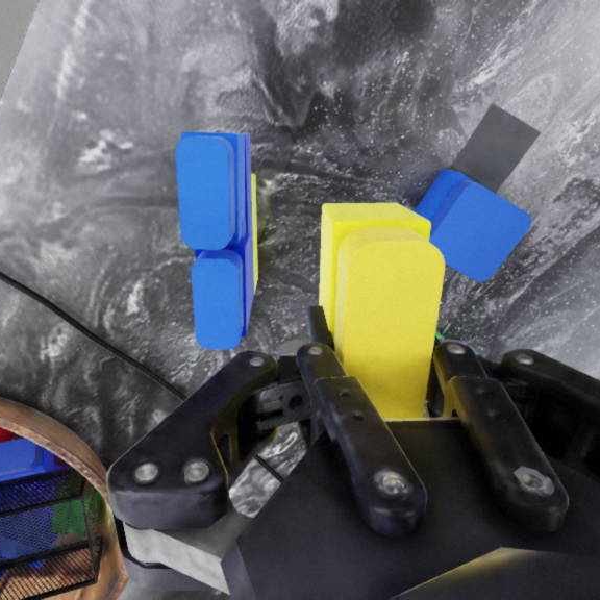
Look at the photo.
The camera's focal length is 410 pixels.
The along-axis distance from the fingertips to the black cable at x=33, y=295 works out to 7.4 inches.
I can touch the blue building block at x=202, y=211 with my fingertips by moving 3.0 inches to the left, 1.4 inches up and 2.7 inches forward.
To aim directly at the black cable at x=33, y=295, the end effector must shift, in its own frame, down.
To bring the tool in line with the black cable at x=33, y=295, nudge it left.
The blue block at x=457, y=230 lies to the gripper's right.
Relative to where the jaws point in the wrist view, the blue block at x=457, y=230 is 0.4 inches up.
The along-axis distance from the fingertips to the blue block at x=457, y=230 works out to 5.5 inches.
